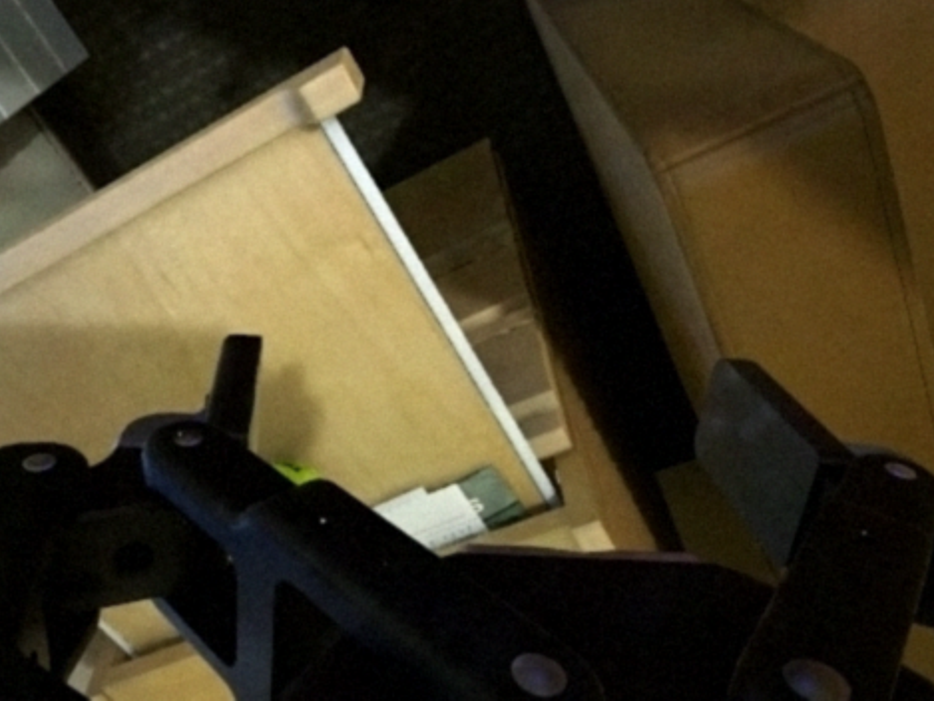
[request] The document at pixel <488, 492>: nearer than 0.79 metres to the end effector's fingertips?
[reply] yes
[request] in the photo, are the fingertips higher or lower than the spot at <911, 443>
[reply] The fingertips are higher in the photo.
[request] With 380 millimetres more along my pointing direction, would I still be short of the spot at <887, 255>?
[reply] no
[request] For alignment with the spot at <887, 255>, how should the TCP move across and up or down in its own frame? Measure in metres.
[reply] Go 0.251 metres right and 0.058 metres down.
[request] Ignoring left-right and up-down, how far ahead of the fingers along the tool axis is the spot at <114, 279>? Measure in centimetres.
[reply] 27.7 centimetres in the pointing direction.
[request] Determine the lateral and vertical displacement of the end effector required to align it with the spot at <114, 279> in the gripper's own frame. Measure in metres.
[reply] It's 0.152 metres left and 0.081 metres down.
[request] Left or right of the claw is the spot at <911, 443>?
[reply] Right for the spot at <911, 443>.
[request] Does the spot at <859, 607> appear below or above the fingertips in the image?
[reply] The spot at <859, 607> appears below the fingertips in the image.
